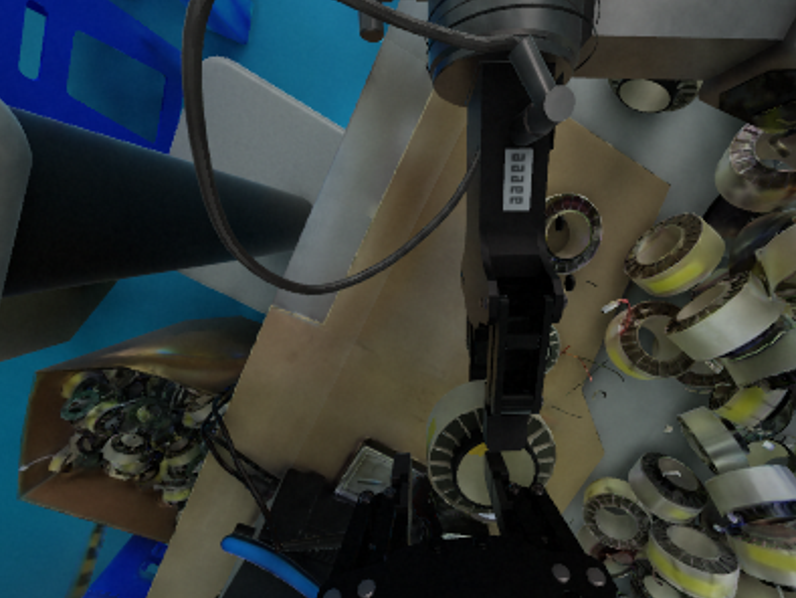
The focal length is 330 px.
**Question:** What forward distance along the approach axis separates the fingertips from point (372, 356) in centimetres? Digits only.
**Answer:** 17.1

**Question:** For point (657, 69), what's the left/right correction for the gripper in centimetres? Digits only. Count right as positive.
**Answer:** 8.7

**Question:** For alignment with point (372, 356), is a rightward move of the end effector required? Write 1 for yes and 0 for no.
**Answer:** 0

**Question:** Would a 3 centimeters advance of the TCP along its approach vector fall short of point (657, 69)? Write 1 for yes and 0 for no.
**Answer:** 0

